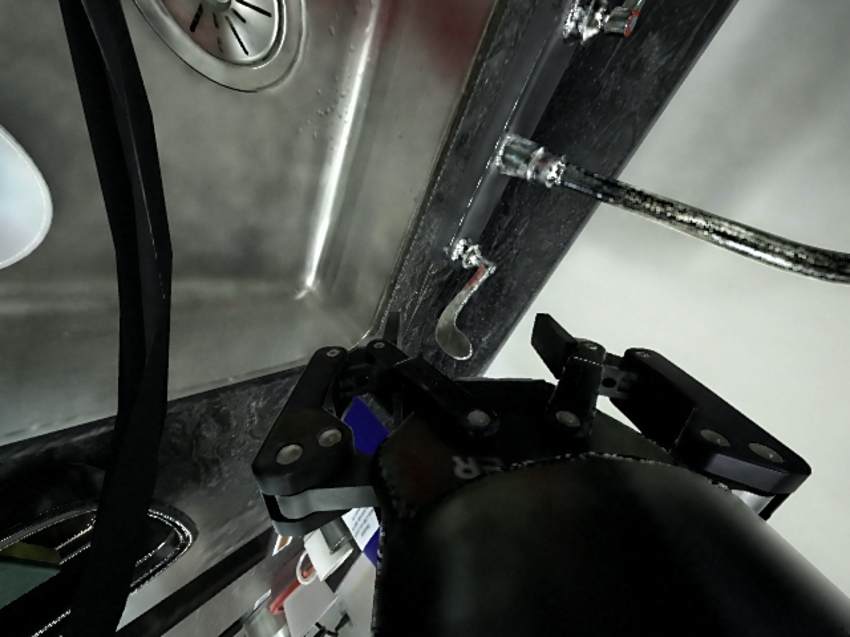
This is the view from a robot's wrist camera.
* **planar gripper move to the tap spout at <764, 254>:** 0.184 meters right, 0.040 meters up
* **the tap lever handle at <628, 17> horizontal side vs hand:** right
* **the spot at <150, 31> offset from fingertips:** 0.213 meters left, 0.176 meters up, 0.097 meters forward
* **closer object to fingertips the spot at <284, 238> vs the spot at <555, 183>:** the spot at <555, 183>
